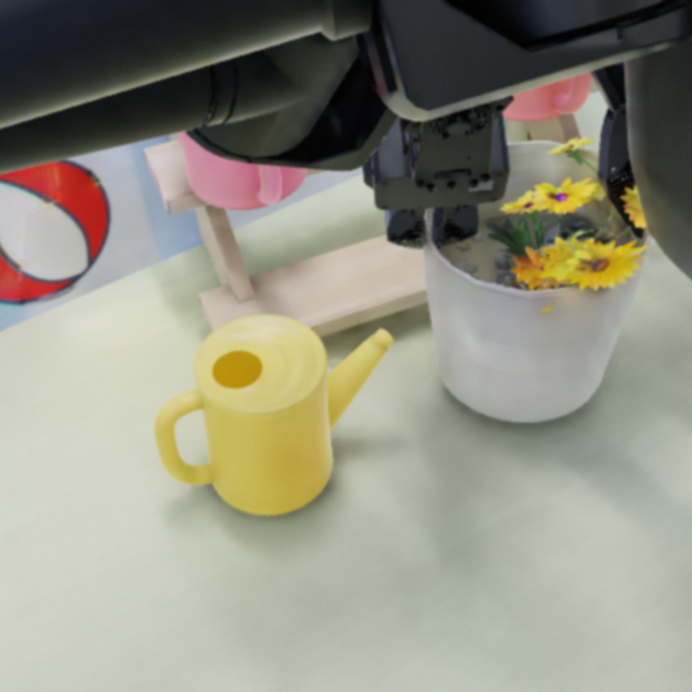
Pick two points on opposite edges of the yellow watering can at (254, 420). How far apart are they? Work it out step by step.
Real size ≈ 14.7 cm
Edges: (220, 495), (300, 322)
Apparent size = √((300 − 220)² + (495 − 322)²) = 191 px
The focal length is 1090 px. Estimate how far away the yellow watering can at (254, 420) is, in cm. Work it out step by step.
Distance = focal length × real size / apparent size = 1090 × 14.7 / 191 = 83.9 cm
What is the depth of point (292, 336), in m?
0.786
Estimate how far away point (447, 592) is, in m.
0.768
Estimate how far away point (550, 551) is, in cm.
78.5
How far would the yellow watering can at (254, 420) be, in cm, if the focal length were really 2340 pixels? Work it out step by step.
Distance = focal length × real size / apparent size = 2340 × 14.7 / 191 = 180.1 cm
